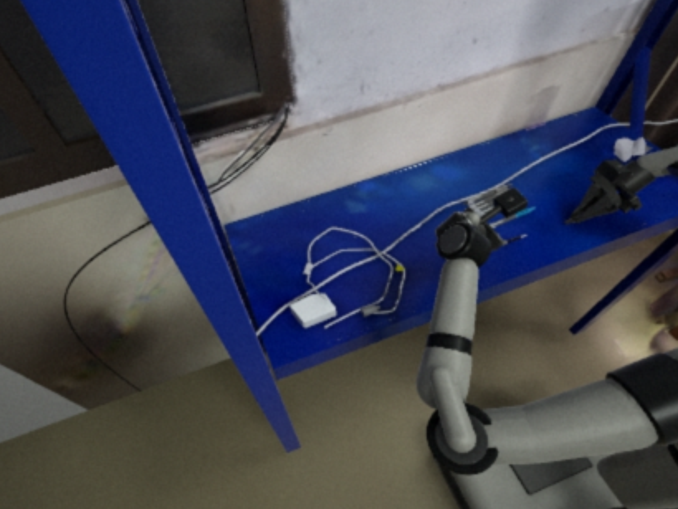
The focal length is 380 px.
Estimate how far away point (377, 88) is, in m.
0.816
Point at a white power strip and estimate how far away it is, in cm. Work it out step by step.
Pixel: (315, 309)
Edges: (296, 318), (330, 301)
Size in the image = √((330 - 296)² + (318 - 301)²) = 38 px
Real size ≈ 7.6 cm
Distance = focal length · real size / size in the image = 380 · 7.6 / 38 = 76.0 cm
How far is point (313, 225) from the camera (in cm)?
90.5
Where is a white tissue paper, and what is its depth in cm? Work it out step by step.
Pixel: (625, 149)
Edges: (615, 150), (652, 148)
Size in the image = √((652 - 615)² + (150 - 148)²) = 37 px
Real size ≈ 8.6 cm
Distance = focal length · real size / size in the image = 380 · 8.6 / 37 = 88.3 cm
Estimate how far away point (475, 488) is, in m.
1.006
